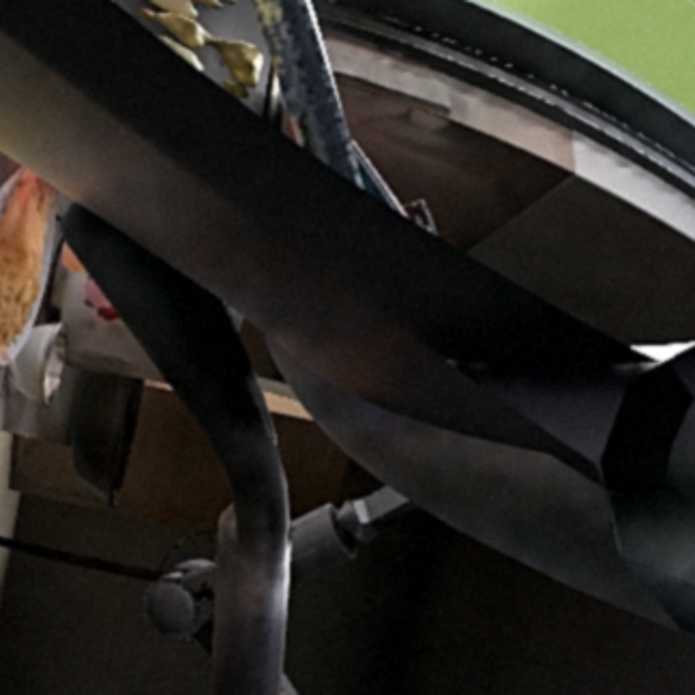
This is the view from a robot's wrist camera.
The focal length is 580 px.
Operator: Range to pixel (151,24) in millimetres? Digits only.
Robot: 150
Operator: What's the depth of the window seen at (380,31) in this frame in millimetres? Digits only.
Robot: 635
Operator: Depth reading at the long steel ladle seen at (297,33) in millimetres? Digits only.
Robot: 148
Operator: Work out how far the long steel ladle seen at (297,33) is from the window seen at (380,31). (in millimetres) Digits only.
Robot: 570
